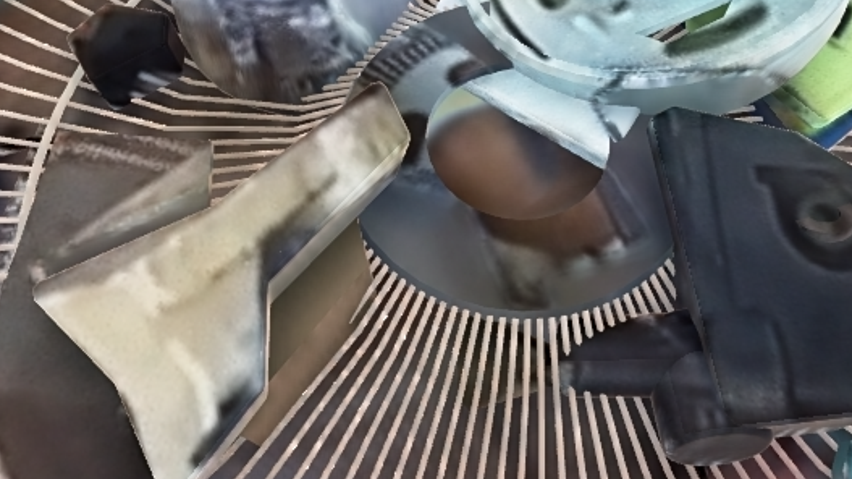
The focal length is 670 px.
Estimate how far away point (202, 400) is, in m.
0.11
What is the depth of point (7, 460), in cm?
11.7
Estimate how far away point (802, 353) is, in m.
0.14
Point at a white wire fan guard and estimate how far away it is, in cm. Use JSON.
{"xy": [416, 230], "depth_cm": 15.6}
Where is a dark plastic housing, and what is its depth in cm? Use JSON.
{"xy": [749, 373], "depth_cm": 13.5}
